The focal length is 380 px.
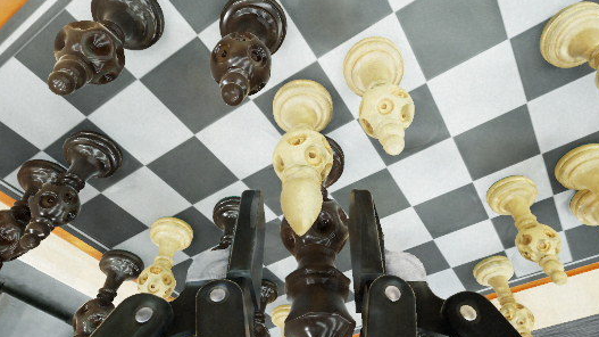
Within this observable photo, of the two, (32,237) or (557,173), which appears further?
(557,173)

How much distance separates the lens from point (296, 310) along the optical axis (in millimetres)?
136

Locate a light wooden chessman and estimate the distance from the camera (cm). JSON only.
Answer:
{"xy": [583, 41], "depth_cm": 15.8}

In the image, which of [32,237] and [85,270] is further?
[85,270]

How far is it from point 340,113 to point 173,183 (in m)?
0.11

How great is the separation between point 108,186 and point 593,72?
0.27 meters

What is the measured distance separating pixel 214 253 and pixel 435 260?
214 millimetres

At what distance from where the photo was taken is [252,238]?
0.12 meters

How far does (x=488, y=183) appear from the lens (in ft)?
0.76

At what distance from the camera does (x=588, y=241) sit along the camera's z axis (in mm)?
265

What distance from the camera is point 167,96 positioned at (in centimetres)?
19.5

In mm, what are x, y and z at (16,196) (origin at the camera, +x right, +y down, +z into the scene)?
(-178, 18, 239)

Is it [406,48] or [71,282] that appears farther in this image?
[71,282]

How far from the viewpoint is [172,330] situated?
3.71 inches

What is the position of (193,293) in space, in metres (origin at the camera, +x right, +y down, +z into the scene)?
(-0.029, 0.034, 0.103)

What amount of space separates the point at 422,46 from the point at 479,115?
0.176 ft

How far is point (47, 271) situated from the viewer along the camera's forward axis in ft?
1.07

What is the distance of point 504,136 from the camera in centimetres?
20.9
